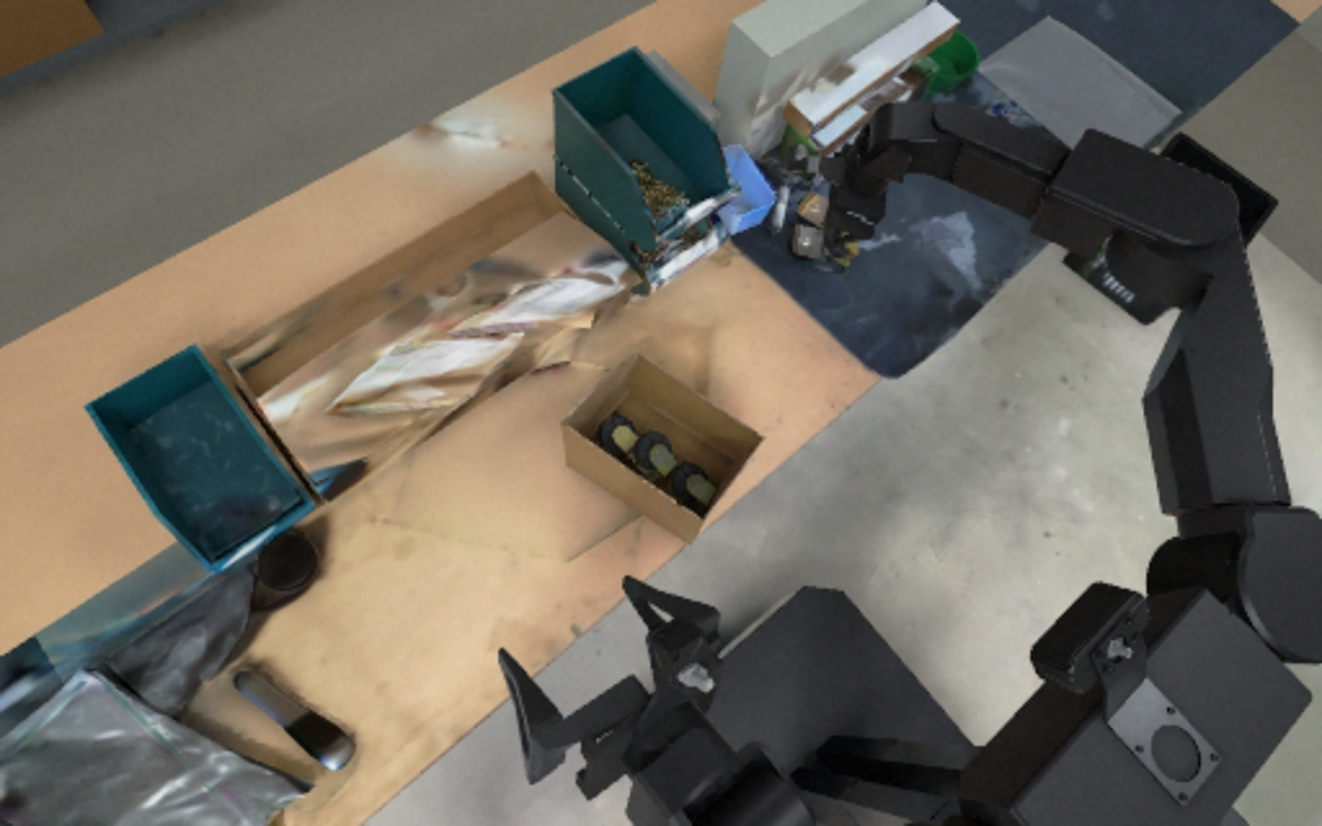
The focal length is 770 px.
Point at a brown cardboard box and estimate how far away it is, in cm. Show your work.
Position in the image: (675, 406)
Endpoints: (583, 395), (726, 492)
Apparent size = √((726 − 583)² + (492 − 395)²) = 173 px
Real size ≈ 21.6 cm
Depth = focal length × real size / apparent size = 770 × 21.6 / 173 = 96.1 cm
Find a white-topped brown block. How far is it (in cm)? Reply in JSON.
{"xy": [845, 76], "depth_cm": 112.4}
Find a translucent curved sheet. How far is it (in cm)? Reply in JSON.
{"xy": [1052, 58], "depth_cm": 132.5}
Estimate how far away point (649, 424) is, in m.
1.03
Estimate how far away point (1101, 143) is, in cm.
79.3
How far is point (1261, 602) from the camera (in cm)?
64.2
